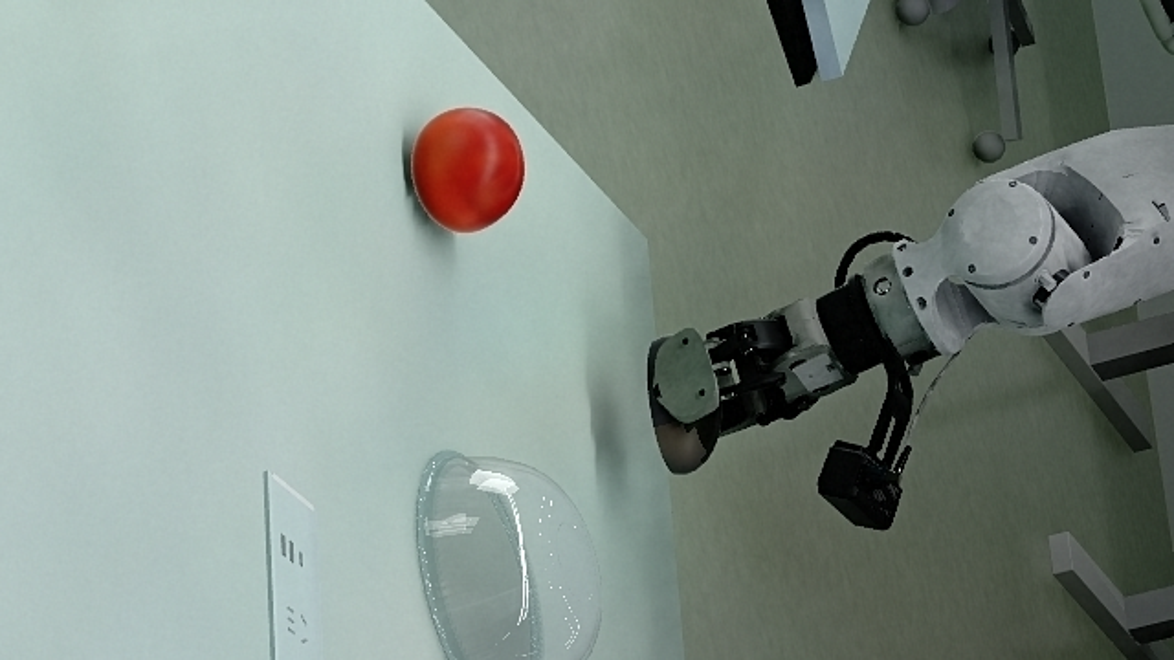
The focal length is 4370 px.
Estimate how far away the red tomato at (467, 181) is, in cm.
274.0
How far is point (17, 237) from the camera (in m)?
2.199
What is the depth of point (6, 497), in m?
2.117
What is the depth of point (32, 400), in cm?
216.8
